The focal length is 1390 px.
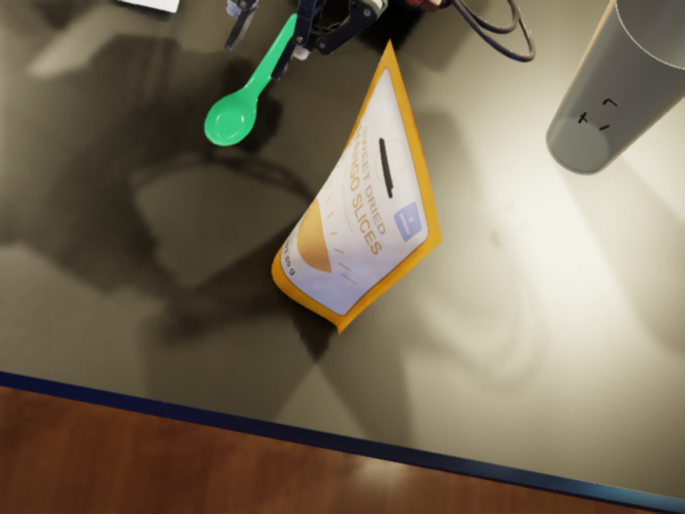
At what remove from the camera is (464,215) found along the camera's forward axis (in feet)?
3.54

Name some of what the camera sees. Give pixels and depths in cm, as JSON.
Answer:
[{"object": "green spoon", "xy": [240, 111], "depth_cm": 106.7}, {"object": "pouch", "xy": [341, 261], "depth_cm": 93.1}]

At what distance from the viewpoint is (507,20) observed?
46.80 inches

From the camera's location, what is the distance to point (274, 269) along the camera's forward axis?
3.295 feet

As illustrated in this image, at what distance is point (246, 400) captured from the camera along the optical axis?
95.7 cm

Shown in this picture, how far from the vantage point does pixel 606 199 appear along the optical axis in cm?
112.5

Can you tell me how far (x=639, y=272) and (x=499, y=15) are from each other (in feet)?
0.85

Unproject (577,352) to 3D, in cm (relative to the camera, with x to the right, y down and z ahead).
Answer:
(17.7, 7.2, 104.7)

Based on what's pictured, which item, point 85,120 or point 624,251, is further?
point 624,251

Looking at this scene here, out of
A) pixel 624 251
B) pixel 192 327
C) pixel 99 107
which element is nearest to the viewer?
pixel 192 327

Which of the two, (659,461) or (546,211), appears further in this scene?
(546,211)

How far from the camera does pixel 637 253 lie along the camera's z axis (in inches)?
43.57

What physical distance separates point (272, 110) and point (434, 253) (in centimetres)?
16.9

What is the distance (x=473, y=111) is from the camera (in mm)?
1132

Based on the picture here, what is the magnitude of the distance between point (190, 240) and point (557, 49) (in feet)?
1.26

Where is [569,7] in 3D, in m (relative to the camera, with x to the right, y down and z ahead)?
(0.199, -0.219, 1.216)

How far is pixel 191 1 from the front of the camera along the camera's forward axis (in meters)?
1.11

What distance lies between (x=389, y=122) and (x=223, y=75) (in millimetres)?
231
